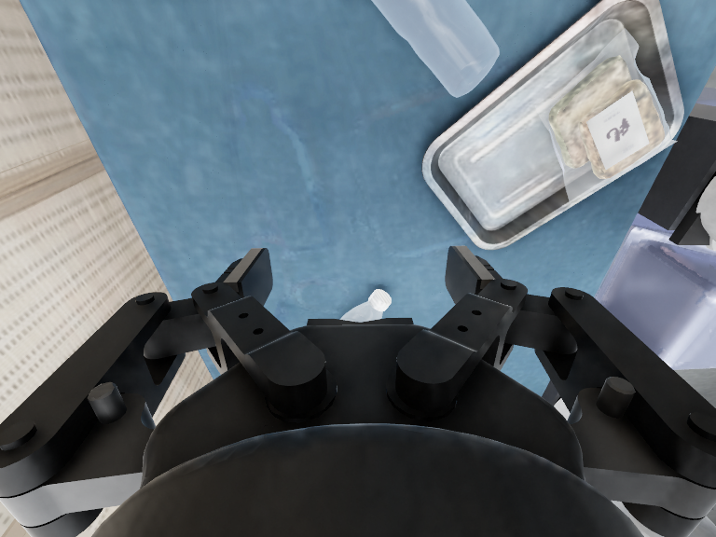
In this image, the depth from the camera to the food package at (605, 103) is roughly 307 mm.
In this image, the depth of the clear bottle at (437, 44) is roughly 273 mm.
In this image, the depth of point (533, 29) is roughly 309 mm.
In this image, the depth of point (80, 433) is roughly 62 mm.
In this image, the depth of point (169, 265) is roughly 469 mm.
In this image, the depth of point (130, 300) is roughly 99 mm.
